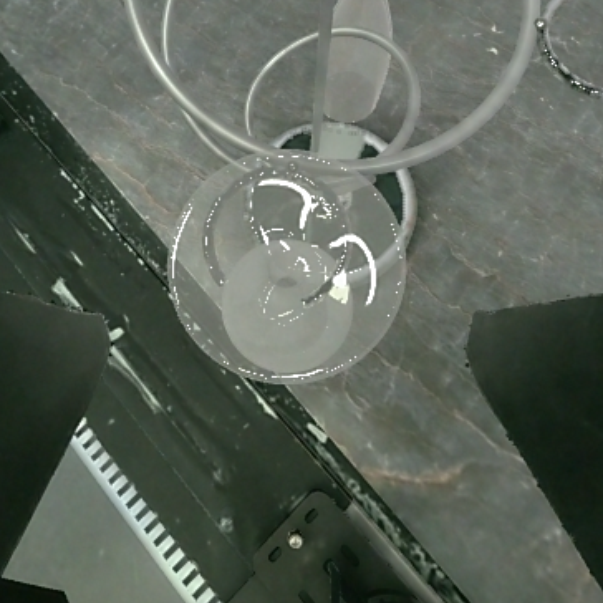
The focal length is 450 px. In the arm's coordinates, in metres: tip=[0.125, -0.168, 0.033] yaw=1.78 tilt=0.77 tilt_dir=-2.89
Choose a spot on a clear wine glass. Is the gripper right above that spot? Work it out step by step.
Clear wine glass: at (284, 241)
Where the gripper would land: (288, 316)
Error right in the image ≈ -0.001 m
Error up in the image ≈ 0.023 m
Image right, in the arm's axes = (cos(yaw), sin(yaw)) = (cos(1.78), sin(1.78)) = (-0.208, 0.978)
Image up, in the arm's axes = (-sin(yaw), cos(yaw)) = (-0.978, -0.208)
Move = error right × image right + error up × image up = -0.001 × (-0.208, 0.978) + 0.023 × (-0.978, -0.208) = (-0.022, -0.006) m
Goal = tip + move = (0.125, -0.168) + (-0.022, -0.006) = (0.103, -0.174) m
Distance to move = √((-0.022)² + (-0.006)²) = 0.023 m
Lined up (within 0.02 m)? 0.023 ≥ 0.02, so no
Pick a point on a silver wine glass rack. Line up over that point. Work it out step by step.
Silver wine glass rack: at (342, 143)
Where the gripper would land: (288, 316)
Error right in the image ≈ 0.044 m
Error up in the image ≈ 0.168 m
Image right, in the arm's axes = (cos(yaw), sin(yaw)) = (cos(1.78), sin(1.78)) = (-0.208, 0.978)
Image up, in the arm's axes = (-sin(yaw), cos(yaw)) = (-0.978, -0.208)
Move = error right × image right + error up × image up = 0.044 × (-0.208, 0.978) + 0.168 × (-0.978, -0.208) = (-0.173, 0.008) m
Goal = tip + move = (0.125, -0.168) + (-0.173, 0.008) = (-0.048, -0.160) m
Distance to move = √((-0.173)² + 0.008²) = 0.173 m
Lined up to begin with (within 0.02 m)? 0.173 ≥ 0.02, so no
